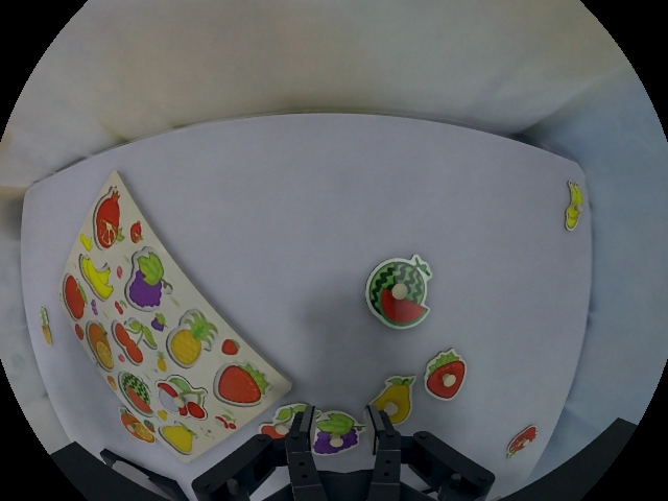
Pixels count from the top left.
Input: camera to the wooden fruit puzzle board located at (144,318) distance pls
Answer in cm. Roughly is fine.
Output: Its depth is about 18 centimetres.
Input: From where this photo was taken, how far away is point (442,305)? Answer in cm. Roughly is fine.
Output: 20 centimetres, roughly.
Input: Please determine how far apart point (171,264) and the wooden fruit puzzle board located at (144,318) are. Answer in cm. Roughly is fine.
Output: My estimate is 7 centimetres.
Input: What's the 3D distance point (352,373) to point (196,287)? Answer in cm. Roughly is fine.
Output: Straight line: 16 centimetres.
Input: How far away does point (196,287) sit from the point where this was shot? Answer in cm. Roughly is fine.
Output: Roughly 18 centimetres.
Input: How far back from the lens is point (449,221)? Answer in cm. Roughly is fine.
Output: Roughly 20 centimetres.
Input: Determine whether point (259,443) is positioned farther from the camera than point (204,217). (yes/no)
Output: No
